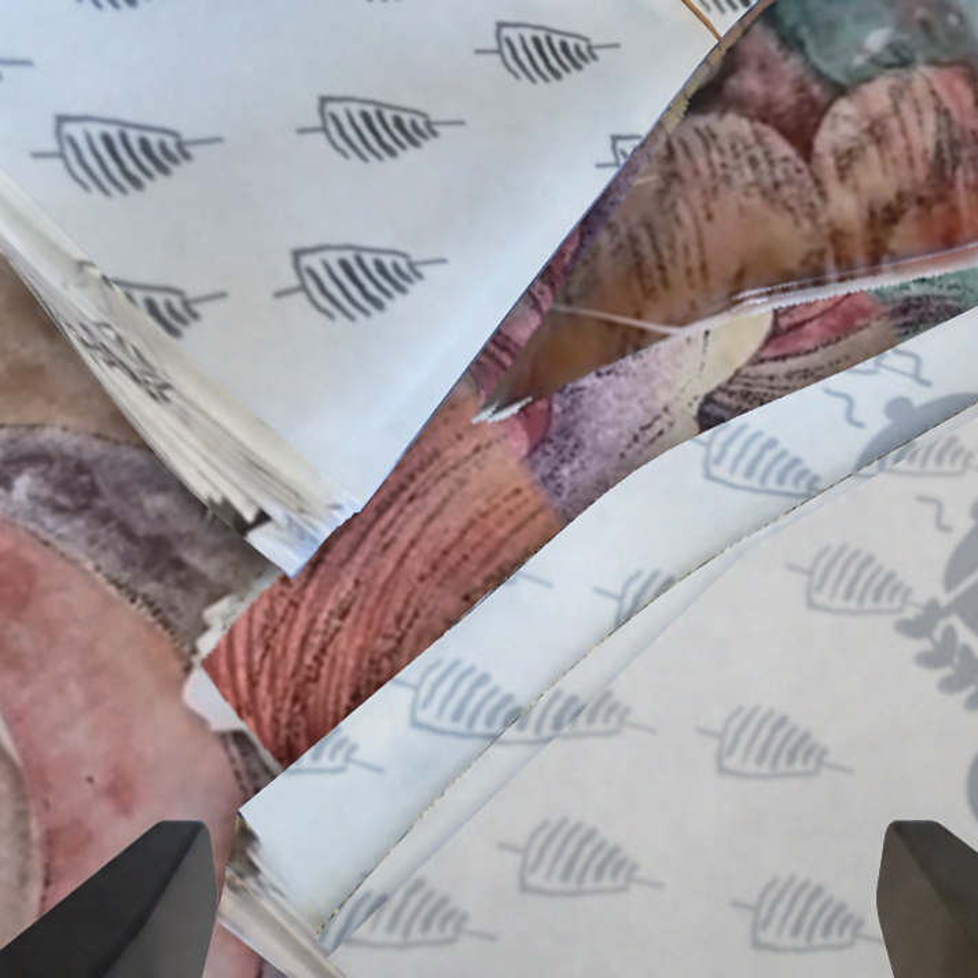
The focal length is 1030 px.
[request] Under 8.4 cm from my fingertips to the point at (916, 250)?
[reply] No
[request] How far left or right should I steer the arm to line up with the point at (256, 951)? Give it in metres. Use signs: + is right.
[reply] -0.055
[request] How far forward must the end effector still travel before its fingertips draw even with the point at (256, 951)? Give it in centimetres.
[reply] 8.0
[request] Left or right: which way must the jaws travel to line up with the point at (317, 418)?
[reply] left
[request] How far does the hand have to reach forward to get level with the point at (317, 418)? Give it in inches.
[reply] 3.8
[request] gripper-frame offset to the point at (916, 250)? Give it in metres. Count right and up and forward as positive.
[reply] 0.090, 0.028, 0.171
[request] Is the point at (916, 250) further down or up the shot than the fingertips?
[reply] Up
